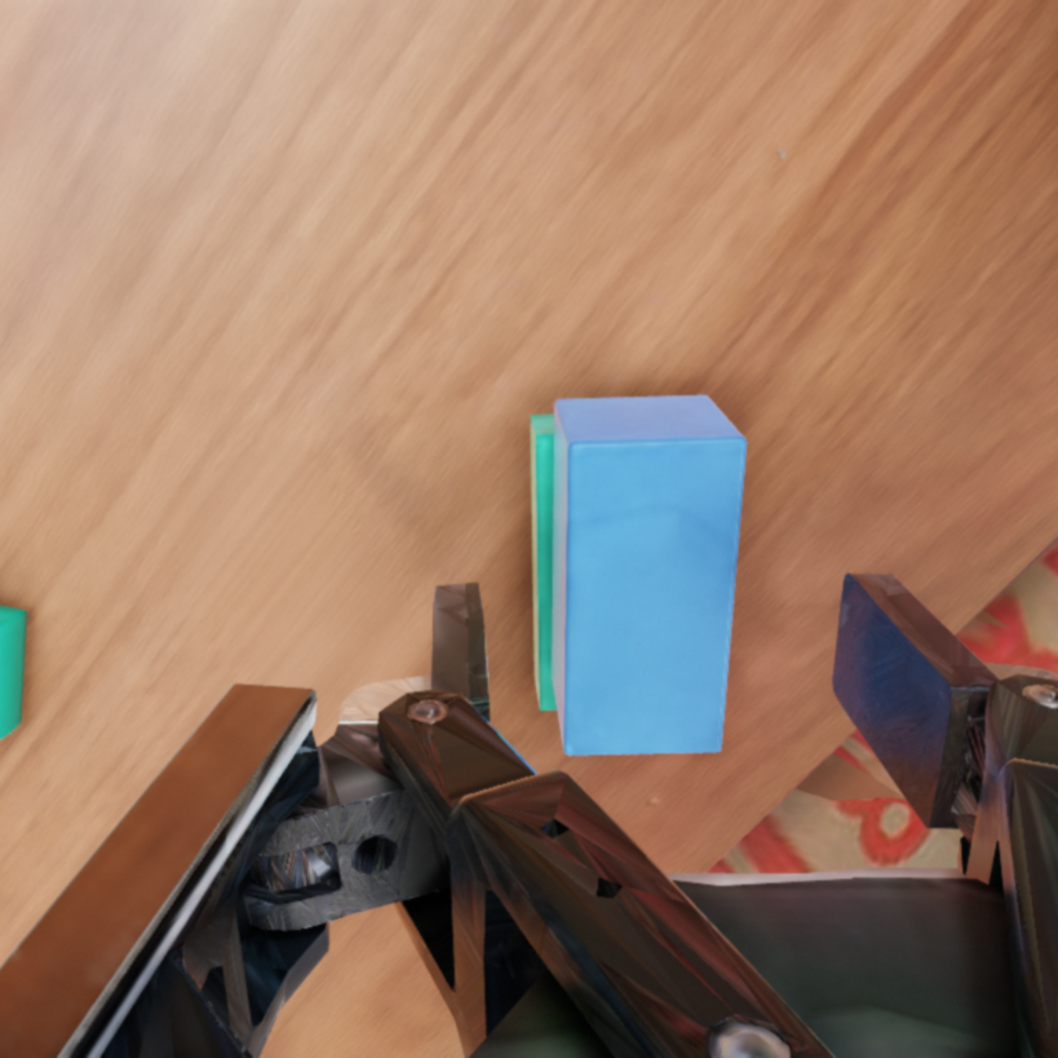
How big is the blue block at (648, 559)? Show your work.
Actual size ≈ 6.4 cm
Endpoints: (646, 753), (650, 396)
Size in pixels = √((650 - 646)² + (753 - 396)²) = 357 px
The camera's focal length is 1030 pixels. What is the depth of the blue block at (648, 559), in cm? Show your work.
Depth = focal length × actual size / size in pixels = 1030 × 6.4 / 357 = 18.5 cm
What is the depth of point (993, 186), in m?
0.195
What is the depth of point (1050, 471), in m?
0.215
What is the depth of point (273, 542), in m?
0.221
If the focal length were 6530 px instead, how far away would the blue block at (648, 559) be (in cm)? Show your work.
Depth = focal length × actual size / size in pixels = 6530 × 6.4 / 357 = 117.1 cm
